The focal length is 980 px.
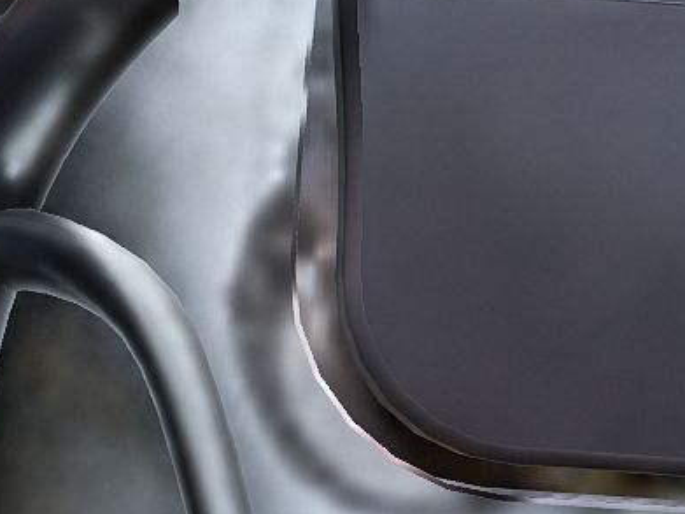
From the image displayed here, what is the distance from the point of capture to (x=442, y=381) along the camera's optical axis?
4.15 inches

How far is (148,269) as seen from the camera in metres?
0.089

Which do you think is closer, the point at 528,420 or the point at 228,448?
the point at 228,448

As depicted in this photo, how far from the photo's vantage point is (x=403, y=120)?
109 mm

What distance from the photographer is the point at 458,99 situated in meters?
0.110

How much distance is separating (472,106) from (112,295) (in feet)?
0.155

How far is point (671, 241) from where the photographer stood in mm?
110

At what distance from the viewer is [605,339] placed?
10.8 cm

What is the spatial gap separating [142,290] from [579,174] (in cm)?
5.2

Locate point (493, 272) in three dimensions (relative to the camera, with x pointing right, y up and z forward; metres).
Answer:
(0.016, -0.002, 0.107)

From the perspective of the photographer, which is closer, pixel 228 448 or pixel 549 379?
pixel 228 448

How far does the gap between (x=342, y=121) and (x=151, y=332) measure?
3.8 centimetres

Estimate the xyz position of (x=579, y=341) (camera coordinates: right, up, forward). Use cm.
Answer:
(2.5, -0.9, 10.7)

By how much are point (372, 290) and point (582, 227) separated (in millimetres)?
24

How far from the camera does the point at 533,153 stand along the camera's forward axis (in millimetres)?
110

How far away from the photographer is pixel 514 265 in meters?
0.108

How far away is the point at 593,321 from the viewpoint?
10.8 centimetres

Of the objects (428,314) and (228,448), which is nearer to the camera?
(228,448)

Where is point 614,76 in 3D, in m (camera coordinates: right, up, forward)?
(0.030, 0.020, 0.112)
